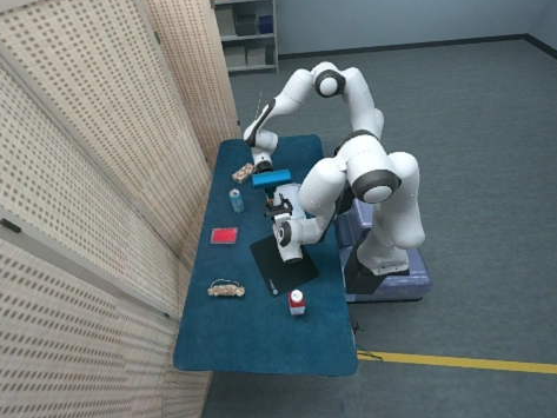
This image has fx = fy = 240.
Prompt: camera to the snack package at <250, 168> longer than camera to the red flat case at <219, 238>?
Response: Yep.

Prompt: Estimate the distance that separates the spot at pixel <216, 181> and the snack package at <250, 168>. [cm] Leave out the unit.
Response: 23

Prompt: Which has the larger distance to the camera, the spot at pixel <154, 88> or the spot at pixel <159, 159>?
Response: spot at pixel <159, 159>

